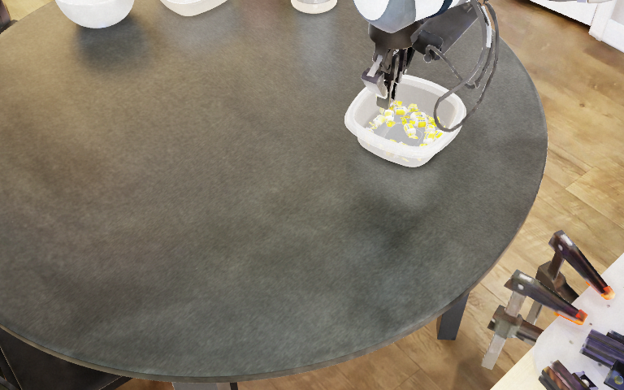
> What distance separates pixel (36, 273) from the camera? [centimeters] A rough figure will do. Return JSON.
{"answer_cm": 99}
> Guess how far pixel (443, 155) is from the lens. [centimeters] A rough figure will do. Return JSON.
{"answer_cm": 114}
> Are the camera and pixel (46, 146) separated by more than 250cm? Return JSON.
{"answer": false}
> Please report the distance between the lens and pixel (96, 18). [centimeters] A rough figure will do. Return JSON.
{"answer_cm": 133}
